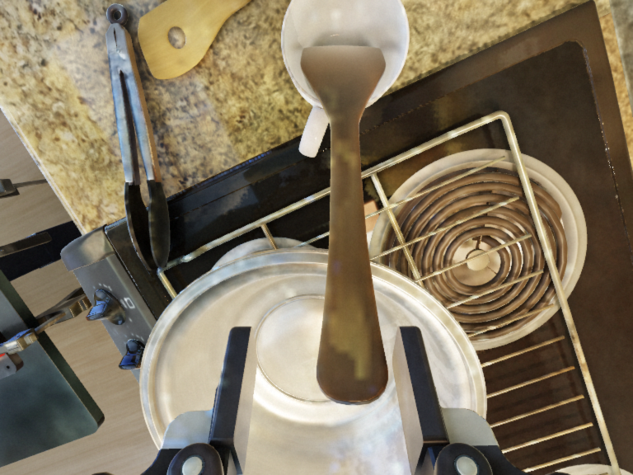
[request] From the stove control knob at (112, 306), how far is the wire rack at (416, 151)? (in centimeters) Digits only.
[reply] 39.4
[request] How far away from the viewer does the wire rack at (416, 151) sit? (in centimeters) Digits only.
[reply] 35.2
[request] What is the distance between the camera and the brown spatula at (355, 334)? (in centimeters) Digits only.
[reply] 12.5
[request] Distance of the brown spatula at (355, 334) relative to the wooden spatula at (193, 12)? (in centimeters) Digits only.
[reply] 36.9
